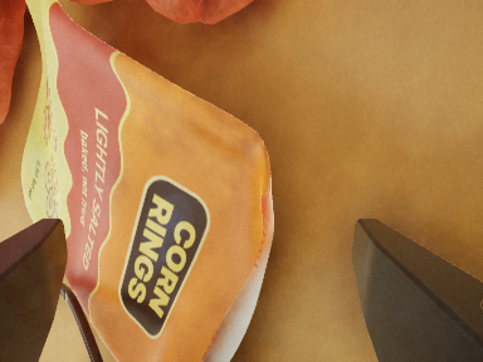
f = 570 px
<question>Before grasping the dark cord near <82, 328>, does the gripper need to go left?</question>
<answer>Yes.</answer>
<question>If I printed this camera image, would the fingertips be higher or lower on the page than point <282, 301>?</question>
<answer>Higher.</answer>
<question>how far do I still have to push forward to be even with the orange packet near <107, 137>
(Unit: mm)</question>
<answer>47</answer>
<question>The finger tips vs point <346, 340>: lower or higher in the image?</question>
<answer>Higher.</answer>
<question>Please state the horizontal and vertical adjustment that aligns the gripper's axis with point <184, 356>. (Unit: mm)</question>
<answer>8 to the left; 53 down</answer>
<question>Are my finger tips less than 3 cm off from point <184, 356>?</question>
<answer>No.</answer>
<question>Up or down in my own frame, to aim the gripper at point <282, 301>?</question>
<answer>down</answer>
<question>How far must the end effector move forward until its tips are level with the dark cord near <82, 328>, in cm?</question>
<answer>4.0</answer>
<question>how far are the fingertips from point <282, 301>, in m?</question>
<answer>0.045</answer>
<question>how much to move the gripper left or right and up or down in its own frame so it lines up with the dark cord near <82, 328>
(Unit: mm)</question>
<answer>42 to the left; 59 down</answer>
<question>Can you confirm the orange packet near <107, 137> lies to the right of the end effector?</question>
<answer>No.</answer>
